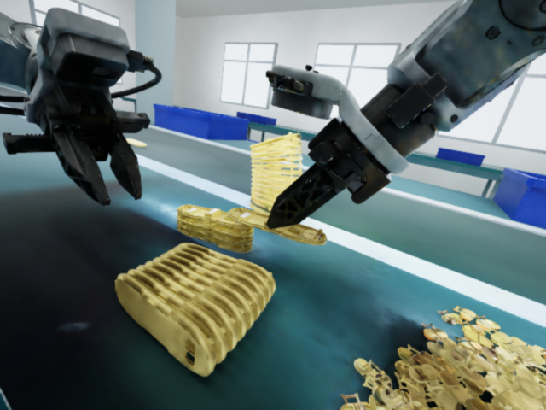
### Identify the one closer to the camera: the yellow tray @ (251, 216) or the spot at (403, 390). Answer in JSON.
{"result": "spot at (403, 390)"}

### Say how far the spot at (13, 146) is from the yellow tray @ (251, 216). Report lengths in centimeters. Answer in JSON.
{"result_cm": 19.8}

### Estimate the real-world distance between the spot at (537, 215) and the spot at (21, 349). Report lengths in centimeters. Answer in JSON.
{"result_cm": 91.6}

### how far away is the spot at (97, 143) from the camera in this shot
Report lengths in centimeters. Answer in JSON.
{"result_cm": 23.5}

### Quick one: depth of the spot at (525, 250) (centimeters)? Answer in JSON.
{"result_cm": 45.7}

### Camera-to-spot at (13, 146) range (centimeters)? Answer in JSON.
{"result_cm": 19.7}

